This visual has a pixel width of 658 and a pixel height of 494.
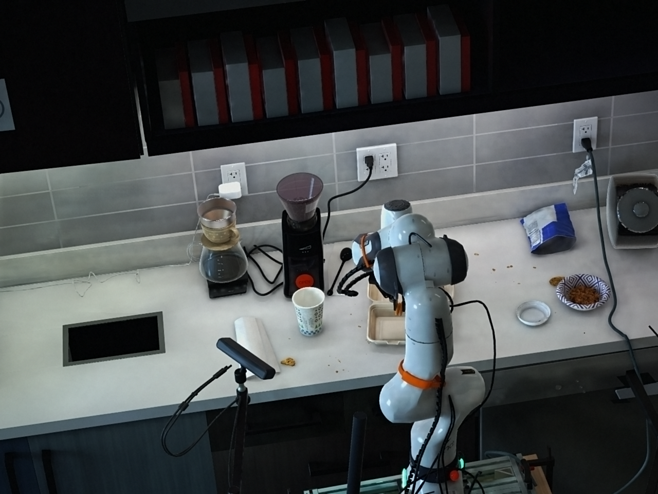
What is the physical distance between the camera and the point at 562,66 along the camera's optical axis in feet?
13.78

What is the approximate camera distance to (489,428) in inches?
175.01

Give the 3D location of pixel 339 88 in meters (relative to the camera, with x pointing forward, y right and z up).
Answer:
(4.061, 0.027, 0.401)

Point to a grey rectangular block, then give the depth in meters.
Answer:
(268, 61), 4.024 meters

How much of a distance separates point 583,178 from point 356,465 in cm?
148.9

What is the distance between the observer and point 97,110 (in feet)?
12.96

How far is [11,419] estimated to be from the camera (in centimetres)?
421.5

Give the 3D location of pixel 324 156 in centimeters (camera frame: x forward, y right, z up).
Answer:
(455.5, -1.2, 25.8)

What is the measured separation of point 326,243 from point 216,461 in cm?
74.7

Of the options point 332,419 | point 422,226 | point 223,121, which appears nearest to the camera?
point 422,226

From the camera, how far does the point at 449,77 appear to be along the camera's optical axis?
4092 millimetres

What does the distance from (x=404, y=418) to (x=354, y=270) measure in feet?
1.44

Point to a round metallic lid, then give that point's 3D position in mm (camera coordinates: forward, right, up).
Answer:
[636, 216], at (4509, 866, 86)

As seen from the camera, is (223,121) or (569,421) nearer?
(223,121)

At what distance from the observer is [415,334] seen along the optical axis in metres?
3.68

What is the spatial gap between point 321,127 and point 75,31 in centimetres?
67.4

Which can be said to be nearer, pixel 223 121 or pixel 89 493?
pixel 223 121

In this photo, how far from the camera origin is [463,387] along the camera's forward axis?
3.79m

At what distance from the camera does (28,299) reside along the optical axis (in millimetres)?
4603
